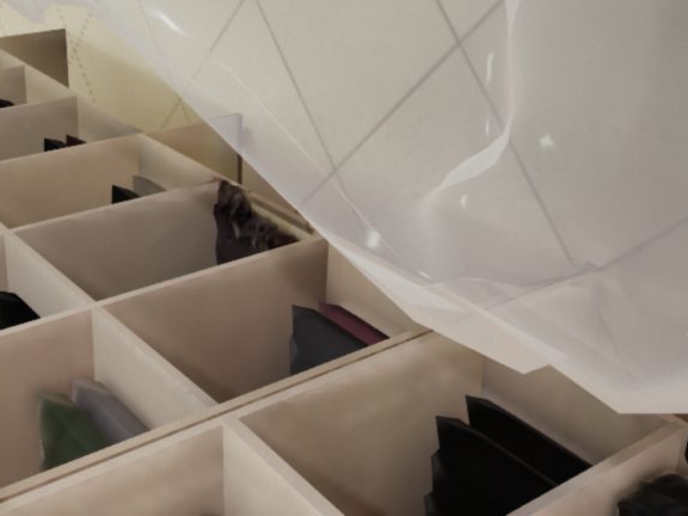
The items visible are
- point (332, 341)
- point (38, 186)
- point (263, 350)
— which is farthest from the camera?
point (38, 186)

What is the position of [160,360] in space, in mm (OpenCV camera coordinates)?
(-224, 125, 1232)

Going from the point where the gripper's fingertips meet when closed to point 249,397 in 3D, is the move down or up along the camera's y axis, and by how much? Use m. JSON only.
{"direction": "down", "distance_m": 0.166}

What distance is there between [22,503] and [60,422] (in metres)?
0.289

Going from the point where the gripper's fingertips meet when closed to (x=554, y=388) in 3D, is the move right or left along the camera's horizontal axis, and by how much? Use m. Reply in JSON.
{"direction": "right", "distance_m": 0.268}

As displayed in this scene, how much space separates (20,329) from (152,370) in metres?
0.197

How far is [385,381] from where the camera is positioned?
1.257 meters

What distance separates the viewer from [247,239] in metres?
1.702

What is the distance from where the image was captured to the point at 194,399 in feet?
3.808

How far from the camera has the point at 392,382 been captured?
1.266 meters

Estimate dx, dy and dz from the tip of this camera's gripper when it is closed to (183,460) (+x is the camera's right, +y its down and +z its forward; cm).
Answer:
(-17.2, 22.7, 99.8)

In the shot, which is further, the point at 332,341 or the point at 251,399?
the point at 332,341

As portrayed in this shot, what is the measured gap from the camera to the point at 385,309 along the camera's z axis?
149.9 cm

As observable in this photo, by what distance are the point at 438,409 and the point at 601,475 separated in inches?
13.01

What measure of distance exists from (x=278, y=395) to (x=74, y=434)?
275 mm

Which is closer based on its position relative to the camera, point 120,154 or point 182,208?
point 182,208

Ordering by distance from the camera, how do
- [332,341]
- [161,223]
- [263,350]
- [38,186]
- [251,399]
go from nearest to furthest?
[251,399] → [332,341] → [263,350] → [161,223] → [38,186]

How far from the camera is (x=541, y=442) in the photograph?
49.26 inches

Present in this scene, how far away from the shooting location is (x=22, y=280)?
1550mm

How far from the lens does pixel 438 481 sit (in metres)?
1.318

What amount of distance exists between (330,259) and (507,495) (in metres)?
0.517

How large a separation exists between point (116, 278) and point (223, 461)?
2.232ft

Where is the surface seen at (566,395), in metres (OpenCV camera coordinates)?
(0.277, 0.172, 1.255)

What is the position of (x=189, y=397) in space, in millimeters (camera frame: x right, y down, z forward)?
(-180, 162, 1169)

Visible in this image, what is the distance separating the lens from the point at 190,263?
1.816 meters

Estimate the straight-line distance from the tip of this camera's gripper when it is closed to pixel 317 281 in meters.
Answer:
1.495
